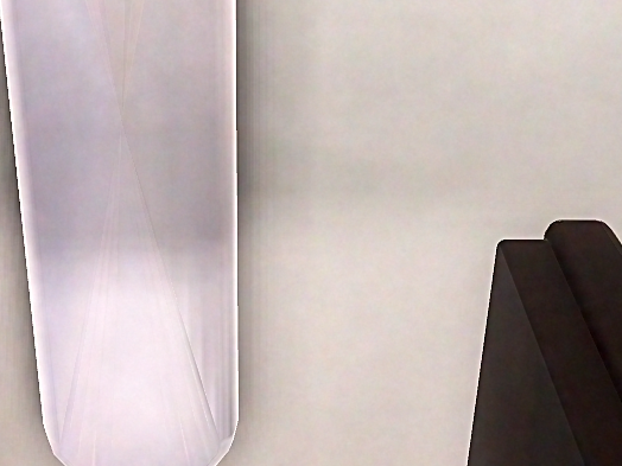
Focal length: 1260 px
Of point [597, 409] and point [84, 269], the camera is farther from point [84, 269].
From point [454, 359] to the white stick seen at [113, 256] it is 4 centimeters.
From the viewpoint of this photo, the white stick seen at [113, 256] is 12 centimeters away.
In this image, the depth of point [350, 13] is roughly 12 centimeters.
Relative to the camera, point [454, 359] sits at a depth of 14 centimeters.
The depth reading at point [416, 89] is 12 centimeters.
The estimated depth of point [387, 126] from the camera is 12 centimeters.
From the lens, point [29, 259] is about 12 centimeters away.
